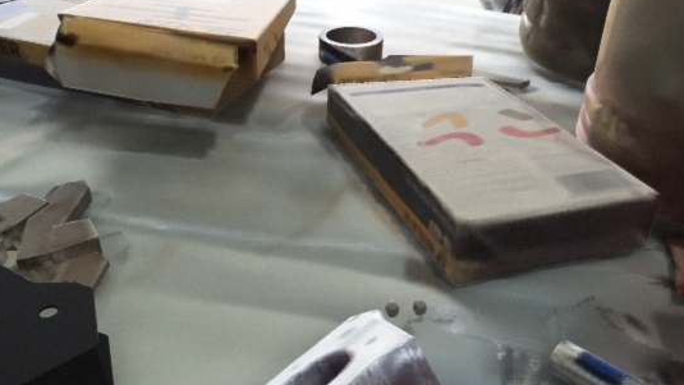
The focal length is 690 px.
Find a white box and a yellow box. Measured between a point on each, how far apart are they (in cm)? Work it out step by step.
White box: pixel (514, 168), depth ≈ 34.1 cm
Yellow box: pixel (179, 14), depth ≈ 41.3 cm
Offset in the image plane ≈ 21.3 cm
Depth offset = 41.3 - 34.1 = 7.2 cm
Distance = √(offset in the image plane² + depth offset²) = √(21.3² + 7.2²) = 22.5 cm
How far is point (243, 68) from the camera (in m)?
0.398
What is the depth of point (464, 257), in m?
0.304
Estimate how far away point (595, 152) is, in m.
0.361
